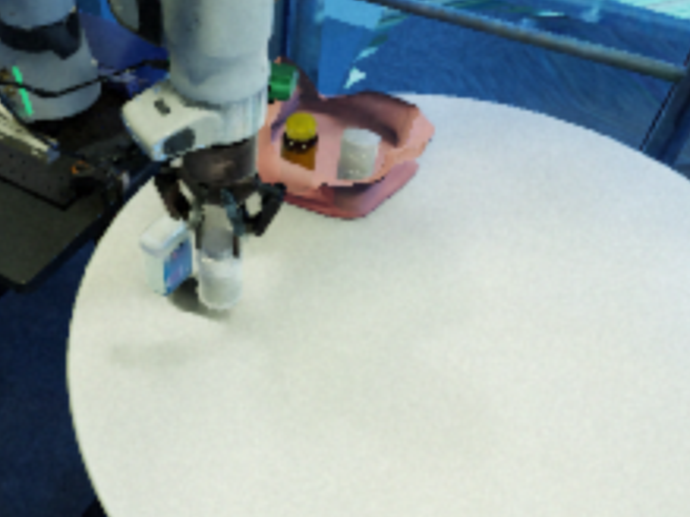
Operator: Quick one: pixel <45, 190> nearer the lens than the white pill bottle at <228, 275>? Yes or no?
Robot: no
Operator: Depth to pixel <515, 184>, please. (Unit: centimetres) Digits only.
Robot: 107.7
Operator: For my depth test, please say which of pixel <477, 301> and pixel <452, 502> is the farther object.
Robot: pixel <477, 301>
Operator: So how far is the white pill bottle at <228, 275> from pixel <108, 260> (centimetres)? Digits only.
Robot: 20.3
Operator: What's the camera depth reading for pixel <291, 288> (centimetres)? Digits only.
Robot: 90.1
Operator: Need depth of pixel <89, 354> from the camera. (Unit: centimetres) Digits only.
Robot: 79.5
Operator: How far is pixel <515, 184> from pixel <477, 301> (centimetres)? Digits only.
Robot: 22.9
